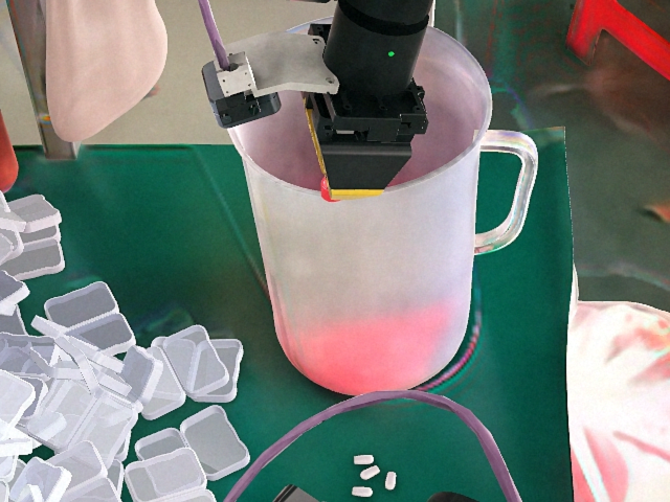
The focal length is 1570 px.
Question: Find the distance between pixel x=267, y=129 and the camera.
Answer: 1.22 m.

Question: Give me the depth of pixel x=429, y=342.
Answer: 1.23 m.

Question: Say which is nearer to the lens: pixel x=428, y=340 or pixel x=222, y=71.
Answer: Pixel x=222, y=71.

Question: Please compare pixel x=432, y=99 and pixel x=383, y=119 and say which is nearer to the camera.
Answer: Pixel x=383, y=119.

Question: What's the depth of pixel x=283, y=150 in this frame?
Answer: 1.25 m.

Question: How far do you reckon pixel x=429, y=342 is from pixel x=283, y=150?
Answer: 0.19 m.

